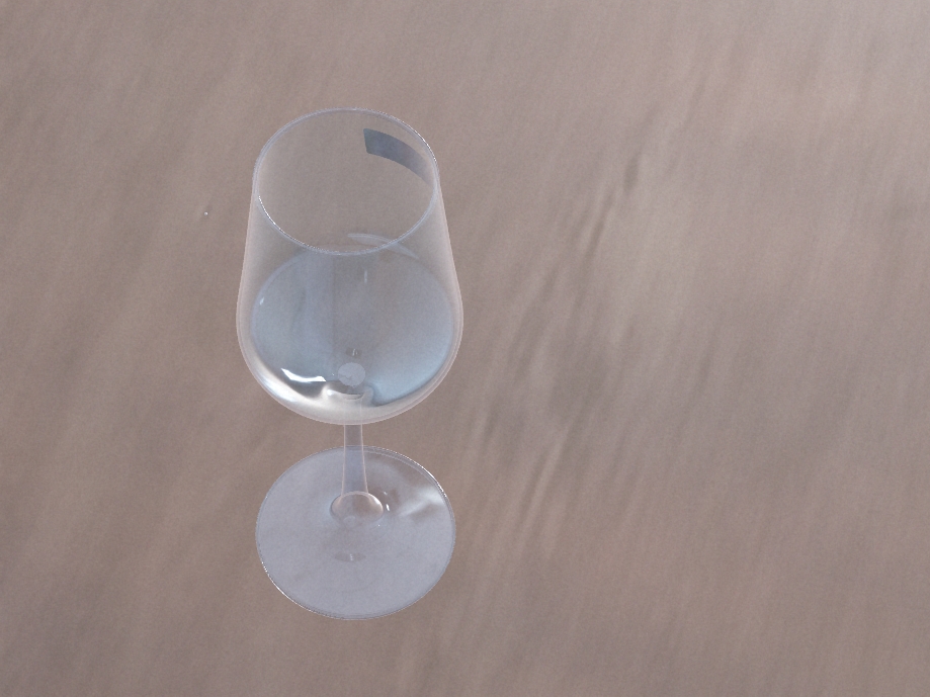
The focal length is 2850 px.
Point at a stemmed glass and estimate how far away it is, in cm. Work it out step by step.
Location: (332, 278)
Opposite edges: (246, 363), (452, 363)
Size in pixels = 452 − 246 = 206 px
Real size ≈ 6.8 cm
Depth = focal length × real size / size in pixels = 2850 × 6.8 / 206 = 94.1 cm
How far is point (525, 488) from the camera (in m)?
1.096
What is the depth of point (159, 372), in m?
1.120
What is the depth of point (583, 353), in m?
1.133
